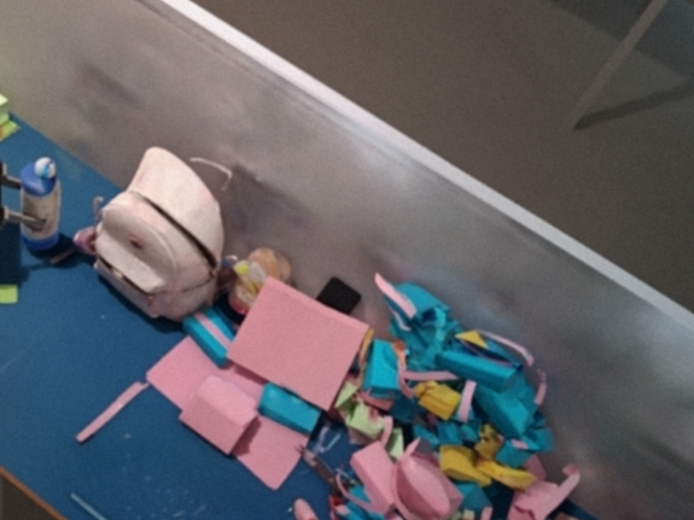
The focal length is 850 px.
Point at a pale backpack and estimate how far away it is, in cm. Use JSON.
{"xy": [167, 203], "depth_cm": 142.7}
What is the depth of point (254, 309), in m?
1.53
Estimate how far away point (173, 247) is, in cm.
142.6
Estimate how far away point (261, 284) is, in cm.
154.2
